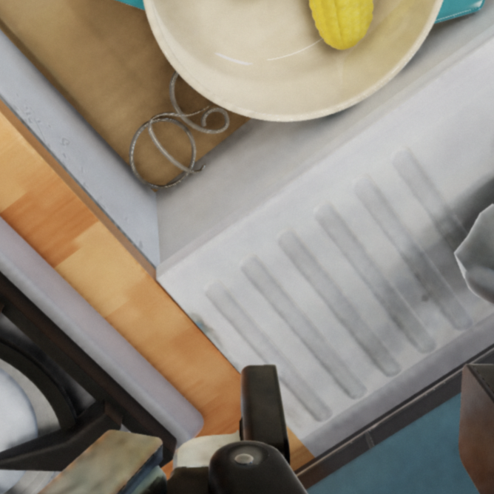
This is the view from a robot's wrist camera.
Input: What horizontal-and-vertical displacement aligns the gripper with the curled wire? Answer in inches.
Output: 1.7 inches left; 1.3 inches up.
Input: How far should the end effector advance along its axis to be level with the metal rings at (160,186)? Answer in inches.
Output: Approximately 9.4 inches.
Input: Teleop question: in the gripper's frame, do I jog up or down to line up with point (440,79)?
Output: Up.
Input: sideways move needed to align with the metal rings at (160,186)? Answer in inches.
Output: 2.5 inches left.
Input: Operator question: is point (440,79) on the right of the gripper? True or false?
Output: True.
